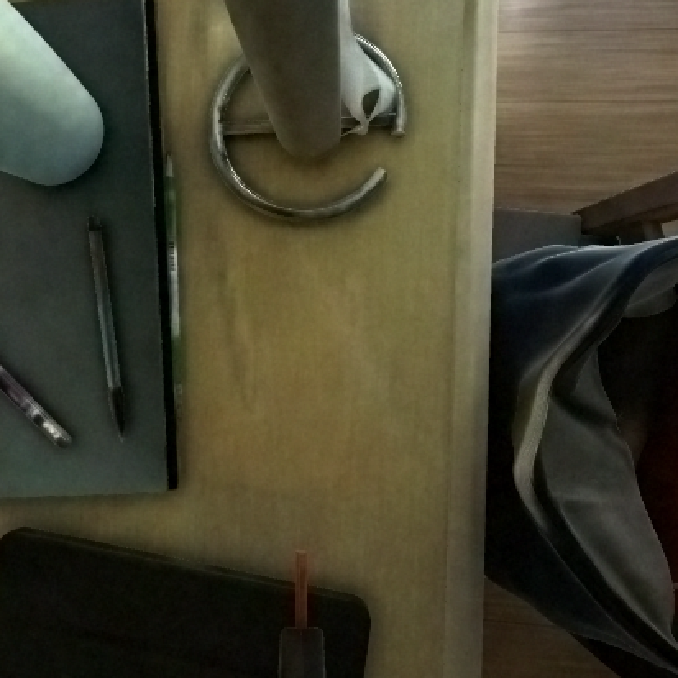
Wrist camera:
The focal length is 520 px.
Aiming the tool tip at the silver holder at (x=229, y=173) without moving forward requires 4.5 centimeters left and 22.9 centimeters up.
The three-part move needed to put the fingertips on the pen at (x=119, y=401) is 11.3 centimeters left, 7.6 centimeters up and 15.2 centimeters forward.
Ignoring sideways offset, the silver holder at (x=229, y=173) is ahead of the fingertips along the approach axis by 15.3 centimeters.
